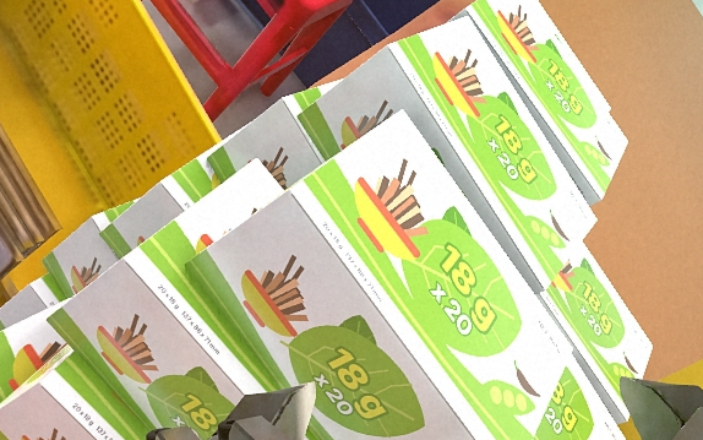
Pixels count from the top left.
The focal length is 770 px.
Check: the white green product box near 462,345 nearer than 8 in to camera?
nope
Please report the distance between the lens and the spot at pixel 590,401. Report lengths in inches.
18.8
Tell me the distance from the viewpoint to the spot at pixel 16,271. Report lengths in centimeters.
123.7
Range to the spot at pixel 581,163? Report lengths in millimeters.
443
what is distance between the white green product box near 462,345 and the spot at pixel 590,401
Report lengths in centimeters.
21.6
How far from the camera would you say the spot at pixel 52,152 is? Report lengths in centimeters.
135.4
